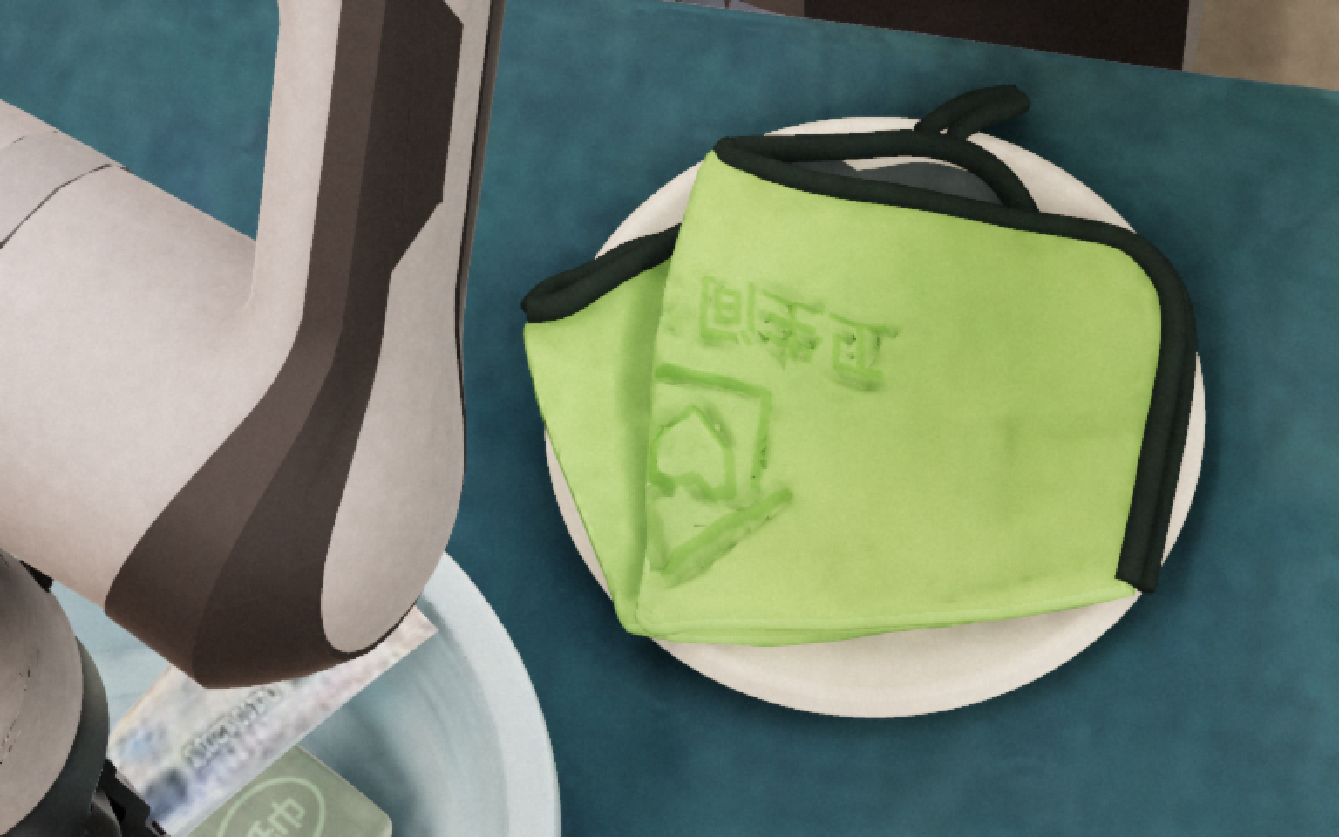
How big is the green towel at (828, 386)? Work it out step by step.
Actual size ≈ 20.5 cm
Edges: (549, 439), (1194, 317)
Apparent size = √((1194 − 549)² + (439 − 317)²) = 656 px
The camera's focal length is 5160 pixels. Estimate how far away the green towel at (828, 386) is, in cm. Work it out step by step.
Depth = focal length × actual size ÷ apparent size = 5160 × 20.5 ÷ 656 = 161.2 cm
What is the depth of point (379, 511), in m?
1.210
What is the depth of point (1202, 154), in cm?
166.8
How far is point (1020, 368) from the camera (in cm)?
161.6
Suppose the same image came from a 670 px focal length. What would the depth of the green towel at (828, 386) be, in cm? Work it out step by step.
Depth = focal length × actual size ÷ apparent size = 670 × 20.5 ÷ 656 = 20.9 cm
